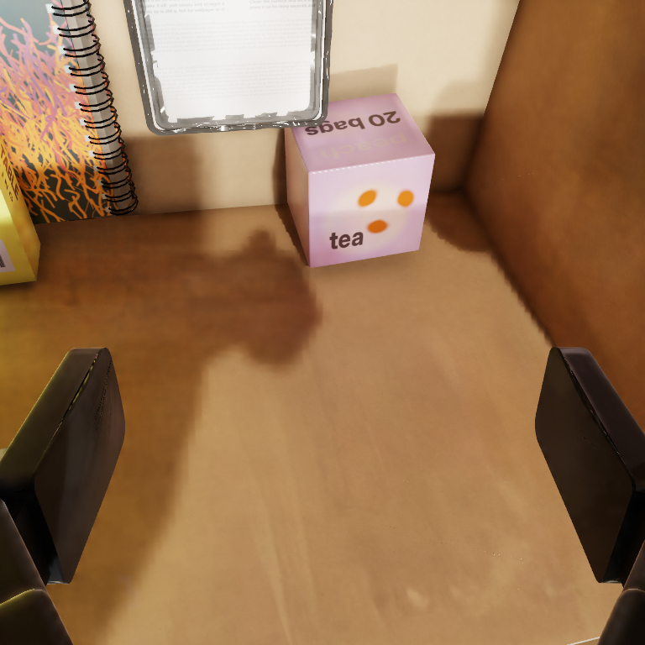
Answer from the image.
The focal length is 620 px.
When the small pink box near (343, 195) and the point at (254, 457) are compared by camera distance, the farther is the small pink box near (343, 195).
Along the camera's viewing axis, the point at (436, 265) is 35 centimeters out.
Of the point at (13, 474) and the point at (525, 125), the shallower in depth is the point at (13, 474).
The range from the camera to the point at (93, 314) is 30 centimeters.
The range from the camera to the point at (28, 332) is 29 centimeters.
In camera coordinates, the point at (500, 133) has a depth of 35 centimeters.
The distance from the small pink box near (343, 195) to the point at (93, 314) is 14 centimeters.
